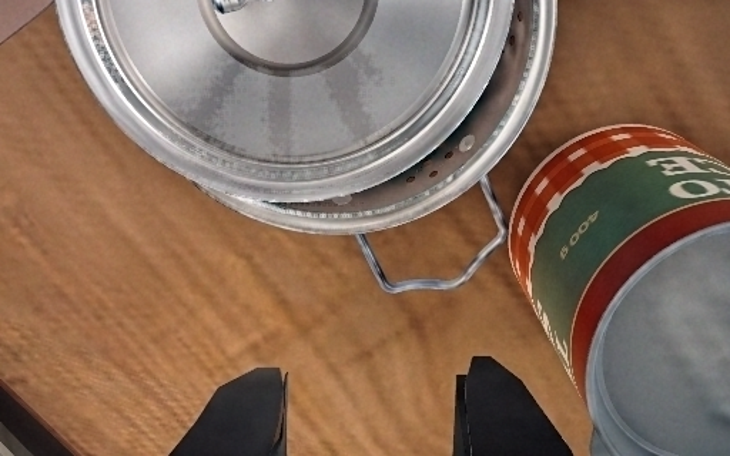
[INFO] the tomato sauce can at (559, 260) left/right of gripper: Right
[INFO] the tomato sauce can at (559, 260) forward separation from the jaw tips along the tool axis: 0.05 meters
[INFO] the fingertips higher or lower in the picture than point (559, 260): Lower
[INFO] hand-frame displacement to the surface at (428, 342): 0.02 meters right, 0.04 meters down and 0.10 meters forward
